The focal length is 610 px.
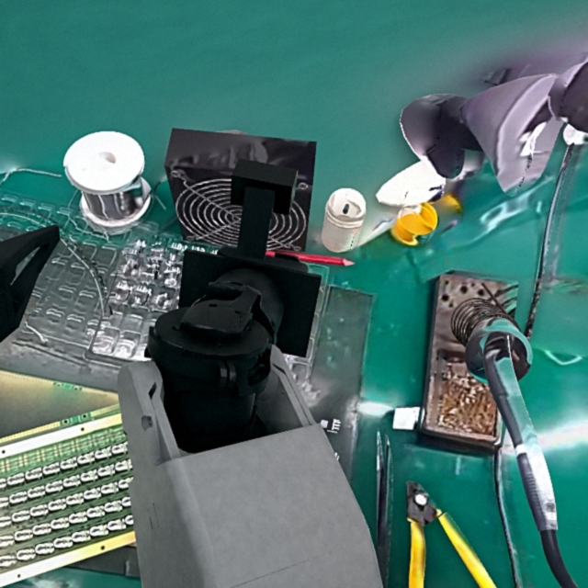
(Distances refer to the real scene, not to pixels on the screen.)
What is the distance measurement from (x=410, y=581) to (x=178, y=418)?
0.263 m

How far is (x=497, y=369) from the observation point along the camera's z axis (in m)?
0.421

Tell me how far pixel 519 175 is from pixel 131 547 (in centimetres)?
49.1

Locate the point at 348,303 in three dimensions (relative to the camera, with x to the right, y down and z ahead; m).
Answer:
(0.051, 0.009, 0.568)

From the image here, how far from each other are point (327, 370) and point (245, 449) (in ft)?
0.828

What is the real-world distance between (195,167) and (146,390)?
0.236 meters

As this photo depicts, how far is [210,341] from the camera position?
1.025 feet

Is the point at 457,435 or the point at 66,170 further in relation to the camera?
the point at 66,170

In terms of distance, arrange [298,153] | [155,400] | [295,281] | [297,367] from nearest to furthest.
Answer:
[155,400] → [295,281] → [298,153] → [297,367]

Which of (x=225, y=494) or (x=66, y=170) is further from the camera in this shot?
(x=66, y=170)

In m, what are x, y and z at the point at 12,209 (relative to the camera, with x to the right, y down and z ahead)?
(-0.276, -0.083, 0.592)

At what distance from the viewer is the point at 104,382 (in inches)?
20.74

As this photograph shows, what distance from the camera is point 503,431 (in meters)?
0.518

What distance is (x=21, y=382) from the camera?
52.4cm

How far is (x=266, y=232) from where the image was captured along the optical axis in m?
0.415

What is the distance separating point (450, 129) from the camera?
0.635 m

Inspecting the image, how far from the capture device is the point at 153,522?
29.2 cm
